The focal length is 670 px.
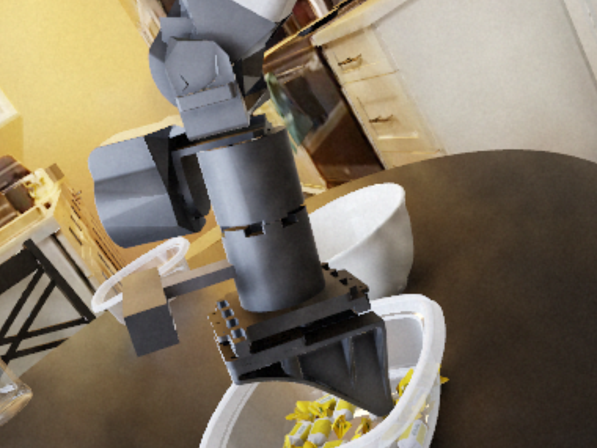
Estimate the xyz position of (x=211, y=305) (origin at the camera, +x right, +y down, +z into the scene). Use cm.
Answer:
(-11.9, 11.2, 90.6)

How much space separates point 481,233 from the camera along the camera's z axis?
0.660 metres

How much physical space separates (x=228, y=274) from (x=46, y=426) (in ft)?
1.816

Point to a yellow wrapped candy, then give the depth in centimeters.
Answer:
[319, 428], 48.0 centimeters

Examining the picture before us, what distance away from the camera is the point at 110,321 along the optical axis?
3.674ft

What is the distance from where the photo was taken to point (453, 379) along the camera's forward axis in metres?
0.473

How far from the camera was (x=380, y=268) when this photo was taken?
59.0 cm

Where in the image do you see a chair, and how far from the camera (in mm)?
(13, 272), 1615 mm

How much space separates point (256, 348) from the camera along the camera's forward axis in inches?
15.88

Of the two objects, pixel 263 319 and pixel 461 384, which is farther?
pixel 461 384

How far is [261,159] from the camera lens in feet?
1.277

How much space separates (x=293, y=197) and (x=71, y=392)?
2.088ft

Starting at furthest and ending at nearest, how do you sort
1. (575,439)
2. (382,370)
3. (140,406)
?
(140,406)
(382,370)
(575,439)

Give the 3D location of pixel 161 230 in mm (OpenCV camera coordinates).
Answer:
(-85, 4, 411)

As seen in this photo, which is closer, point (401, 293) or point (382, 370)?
point (382, 370)

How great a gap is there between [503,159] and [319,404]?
1.413 feet

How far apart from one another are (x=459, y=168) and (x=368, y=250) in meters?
0.325

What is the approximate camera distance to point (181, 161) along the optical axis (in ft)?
1.322

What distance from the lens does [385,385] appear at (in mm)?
444
